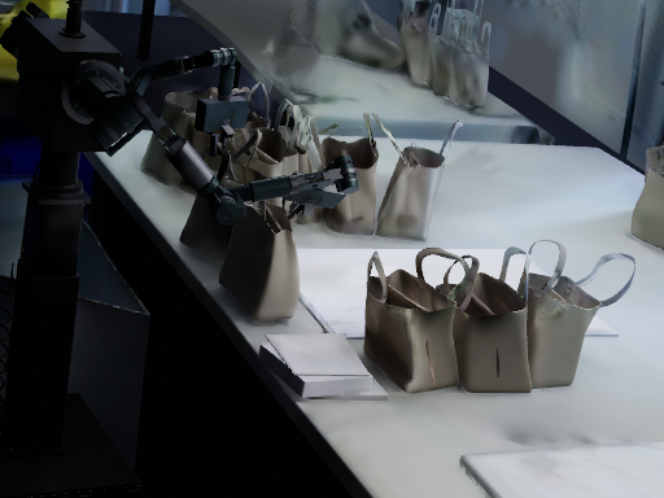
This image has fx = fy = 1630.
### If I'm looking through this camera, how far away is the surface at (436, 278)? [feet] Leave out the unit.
16.2

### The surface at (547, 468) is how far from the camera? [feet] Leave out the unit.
12.8

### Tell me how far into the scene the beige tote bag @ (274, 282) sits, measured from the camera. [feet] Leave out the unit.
14.4

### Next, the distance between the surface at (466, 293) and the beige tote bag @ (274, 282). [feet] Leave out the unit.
1.8

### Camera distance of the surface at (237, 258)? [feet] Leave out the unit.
14.9

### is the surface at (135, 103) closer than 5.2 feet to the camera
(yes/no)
no

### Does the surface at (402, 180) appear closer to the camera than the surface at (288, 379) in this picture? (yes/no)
no

